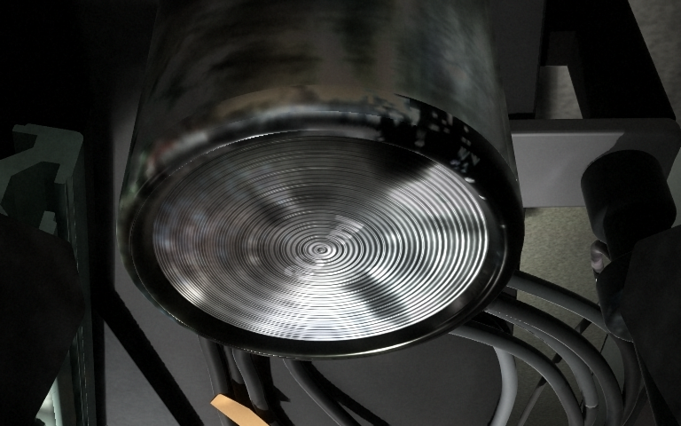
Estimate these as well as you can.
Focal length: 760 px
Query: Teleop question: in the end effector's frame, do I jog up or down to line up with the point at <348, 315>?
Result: down
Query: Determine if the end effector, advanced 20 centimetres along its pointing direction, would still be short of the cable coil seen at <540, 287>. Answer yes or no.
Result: no
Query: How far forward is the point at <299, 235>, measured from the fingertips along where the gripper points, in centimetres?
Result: 0.7 centimetres
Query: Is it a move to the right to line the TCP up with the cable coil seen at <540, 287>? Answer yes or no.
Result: yes
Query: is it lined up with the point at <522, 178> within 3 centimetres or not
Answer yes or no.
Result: no
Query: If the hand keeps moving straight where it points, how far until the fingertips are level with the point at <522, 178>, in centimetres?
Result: 8.8 centimetres
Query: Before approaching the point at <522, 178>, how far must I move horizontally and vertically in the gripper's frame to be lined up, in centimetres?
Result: 4.5 centimetres to the right, then 3.4 centimetres down
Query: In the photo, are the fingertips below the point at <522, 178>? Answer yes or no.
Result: yes
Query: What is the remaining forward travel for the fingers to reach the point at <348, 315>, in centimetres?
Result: 1.3 centimetres
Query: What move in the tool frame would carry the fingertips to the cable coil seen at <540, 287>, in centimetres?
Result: 6.0 centimetres to the right, then 8.2 centimetres down, then 10.6 centimetres forward
